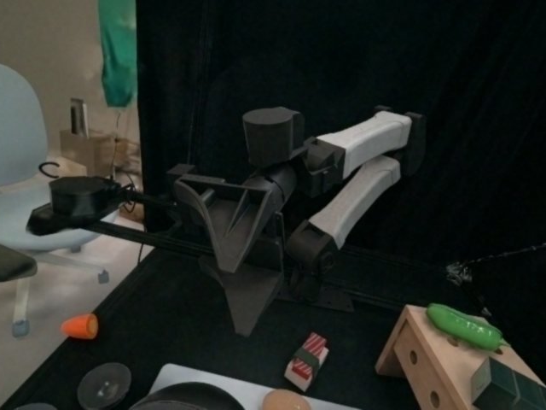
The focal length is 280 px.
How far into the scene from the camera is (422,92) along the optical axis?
62.3 cm

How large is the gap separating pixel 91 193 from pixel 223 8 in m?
0.48

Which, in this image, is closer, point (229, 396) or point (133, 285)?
point (229, 396)

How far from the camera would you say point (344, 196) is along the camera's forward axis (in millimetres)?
518

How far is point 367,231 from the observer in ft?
2.48

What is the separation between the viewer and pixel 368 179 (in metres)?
0.52

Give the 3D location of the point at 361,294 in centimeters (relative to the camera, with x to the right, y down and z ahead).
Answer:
(18.8, 18.9, 59.6)

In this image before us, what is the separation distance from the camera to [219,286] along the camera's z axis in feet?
1.75

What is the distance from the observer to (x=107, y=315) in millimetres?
427

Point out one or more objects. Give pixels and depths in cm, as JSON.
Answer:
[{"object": "green toy pea pod", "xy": [462, 328], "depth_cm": 33.5}, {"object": "orange carrot", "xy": [84, 322], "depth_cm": 37.4}, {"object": "small gray bowl", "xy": [95, 386], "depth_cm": 32.9}]

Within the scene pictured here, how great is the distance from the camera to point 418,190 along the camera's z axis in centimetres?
68.3

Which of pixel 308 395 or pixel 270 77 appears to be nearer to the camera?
pixel 308 395

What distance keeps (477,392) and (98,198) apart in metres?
0.70

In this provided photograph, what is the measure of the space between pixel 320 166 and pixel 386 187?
237 millimetres

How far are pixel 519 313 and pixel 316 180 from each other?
55.0 centimetres

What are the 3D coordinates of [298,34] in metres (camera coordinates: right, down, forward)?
(0.054, -0.364, 0.602)

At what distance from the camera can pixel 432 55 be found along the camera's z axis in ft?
1.93
